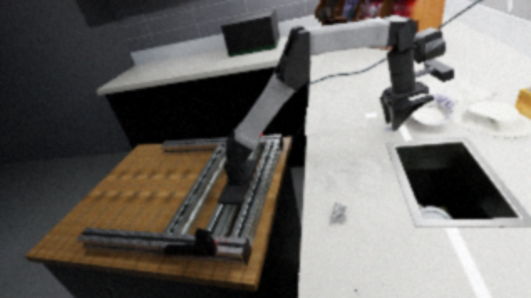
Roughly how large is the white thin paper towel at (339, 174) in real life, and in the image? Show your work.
Real size ≈ 15.8 cm
Opposite edges: (313, 174), (383, 174)
Size in pixels = 383 − 313 = 70 px
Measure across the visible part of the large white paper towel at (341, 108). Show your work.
Real size ≈ 18.4 cm
Opposite edges: (306, 114), (363, 106)
Size in pixels = √((363 − 306)² + (114 − 106)²) = 58 px
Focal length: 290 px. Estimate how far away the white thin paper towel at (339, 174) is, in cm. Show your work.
Distance = focal length × real size / size in pixels = 290 × 15.8 / 70 = 65.5 cm
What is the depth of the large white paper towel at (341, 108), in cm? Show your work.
Distance = focal length × real size / size in pixels = 290 × 18.4 / 58 = 92.0 cm
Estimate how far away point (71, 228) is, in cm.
93.9
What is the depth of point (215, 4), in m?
2.055
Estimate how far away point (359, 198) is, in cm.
62.6
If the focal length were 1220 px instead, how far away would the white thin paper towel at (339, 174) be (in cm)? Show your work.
Distance = focal length × real size / size in pixels = 1220 × 15.8 / 70 = 275.4 cm
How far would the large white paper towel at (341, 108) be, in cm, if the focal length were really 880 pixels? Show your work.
Distance = focal length × real size / size in pixels = 880 × 18.4 / 58 = 279.2 cm
